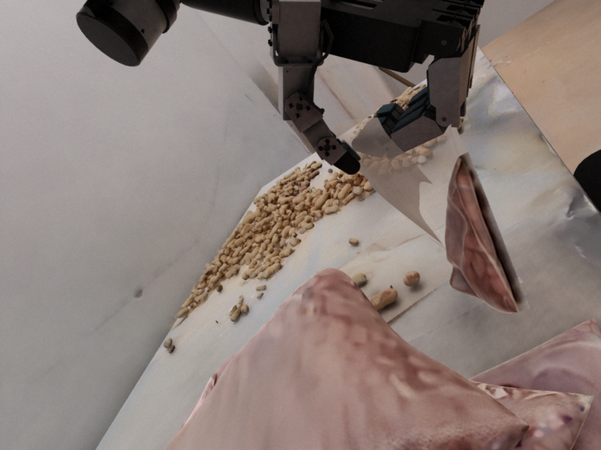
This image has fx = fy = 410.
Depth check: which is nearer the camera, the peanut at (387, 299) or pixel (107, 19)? Pixel (107, 19).
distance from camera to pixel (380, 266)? 22.0 inches.
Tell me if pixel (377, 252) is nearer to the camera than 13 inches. No.
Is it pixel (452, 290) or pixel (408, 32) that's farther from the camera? Pixel (452, 290).
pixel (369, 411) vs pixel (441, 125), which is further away Pixel (441, 125).
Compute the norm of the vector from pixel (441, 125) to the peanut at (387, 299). 8.7 inches.
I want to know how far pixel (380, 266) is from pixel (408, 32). 13.1 inches.
